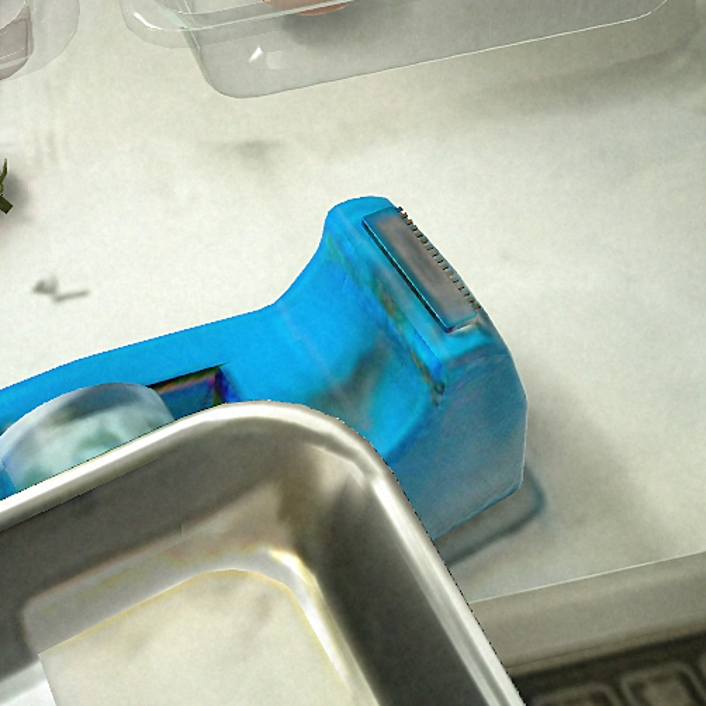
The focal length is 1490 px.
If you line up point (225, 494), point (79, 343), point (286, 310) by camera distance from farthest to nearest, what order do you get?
point (79, 343), point (286, 310), point (225, 494)

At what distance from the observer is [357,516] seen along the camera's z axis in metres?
0.22

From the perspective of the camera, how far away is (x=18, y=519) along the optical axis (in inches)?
8.64

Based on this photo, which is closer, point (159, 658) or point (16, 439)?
point (159, 658)

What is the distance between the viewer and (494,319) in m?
0.38

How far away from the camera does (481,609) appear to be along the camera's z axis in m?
0.25

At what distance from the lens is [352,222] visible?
316 mm

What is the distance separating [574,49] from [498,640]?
231 millimetres

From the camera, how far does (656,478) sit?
35.4cm

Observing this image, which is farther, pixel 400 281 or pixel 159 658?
pixel 400 281

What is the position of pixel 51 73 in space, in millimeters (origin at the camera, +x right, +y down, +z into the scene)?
(-90, -84, 445)

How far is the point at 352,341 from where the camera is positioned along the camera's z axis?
319 millimetres

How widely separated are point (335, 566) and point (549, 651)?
0.05 m

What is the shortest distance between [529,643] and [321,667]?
0.154 ft

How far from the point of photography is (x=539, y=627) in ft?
0.82

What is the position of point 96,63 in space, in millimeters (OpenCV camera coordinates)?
(-77, -86, 445)

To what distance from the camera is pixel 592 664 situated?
249 mm

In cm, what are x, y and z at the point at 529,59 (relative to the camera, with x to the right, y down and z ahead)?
(5.1, -8.4, 42.7)

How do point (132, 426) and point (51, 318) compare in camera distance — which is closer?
point (132, 426)

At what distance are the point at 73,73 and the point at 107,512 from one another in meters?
0.25

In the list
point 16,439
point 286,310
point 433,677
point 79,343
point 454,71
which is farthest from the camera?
point 454,71

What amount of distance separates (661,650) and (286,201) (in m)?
0.19

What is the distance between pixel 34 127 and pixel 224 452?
237 millimetres
